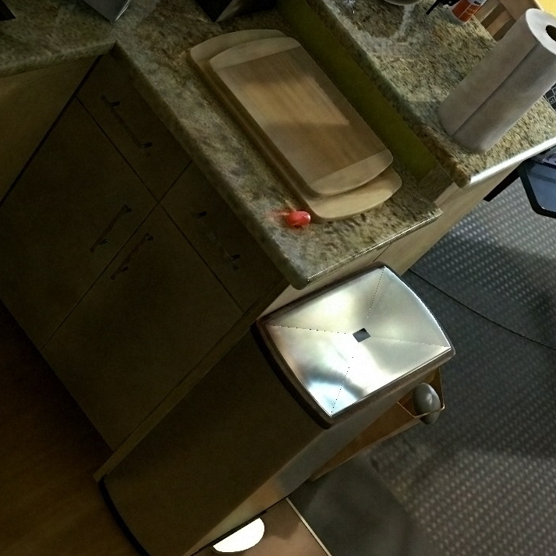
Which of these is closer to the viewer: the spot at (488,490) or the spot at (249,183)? spot at (249,183)
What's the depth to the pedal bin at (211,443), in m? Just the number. 2.63
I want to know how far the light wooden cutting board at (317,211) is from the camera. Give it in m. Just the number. 2.45
